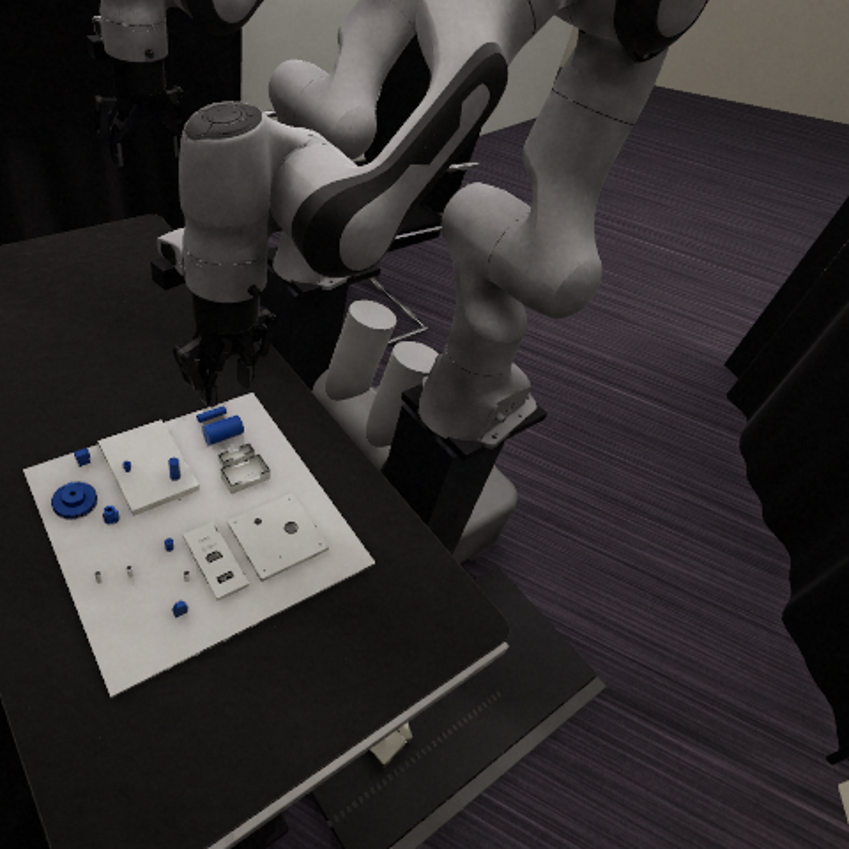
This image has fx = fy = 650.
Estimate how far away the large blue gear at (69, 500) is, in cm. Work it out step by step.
Physical span ≈ 6.3 cm
Edge pixels: (51, 500), (96, 500)
Span in pixels = 96 - 51 = 45 px
Depth = focal length × physical span / span in pixels = 650 × 6.3 / 45 = 91.0 cm
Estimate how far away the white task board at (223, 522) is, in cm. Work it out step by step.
Physical span ≈ 38.2 cm
Edge pixels: (67, 583), (319, 485)
Span in pixels = √((319 - 67)² + (583 - 485)²) = 270 px
Depth = focal length × physical span / span in pixels = 650 × 38.2 / 270 = 92.0 cm
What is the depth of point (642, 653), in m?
1.707
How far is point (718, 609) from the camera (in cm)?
182.4
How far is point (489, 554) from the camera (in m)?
1.864
